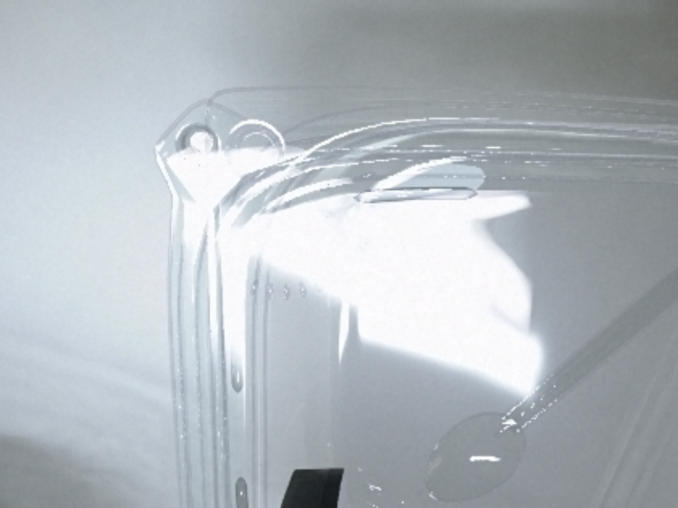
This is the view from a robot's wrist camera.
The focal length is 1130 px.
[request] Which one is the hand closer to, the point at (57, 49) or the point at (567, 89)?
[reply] The point at (567, 89)
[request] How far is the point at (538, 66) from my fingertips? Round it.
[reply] Around 17cm
